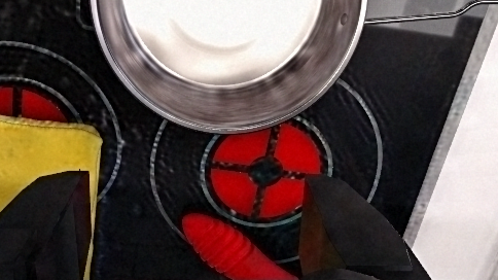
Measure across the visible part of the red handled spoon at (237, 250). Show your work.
Actual size ≈ 2.2 cm
Edge pixels: (221, 272), (248, 238)
Size in the image = sqrt((248 - 221)^2 + (272 - 238)^2) = 43 px
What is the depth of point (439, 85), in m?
0.243
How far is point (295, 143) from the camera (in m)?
0.253
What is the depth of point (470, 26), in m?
0.231
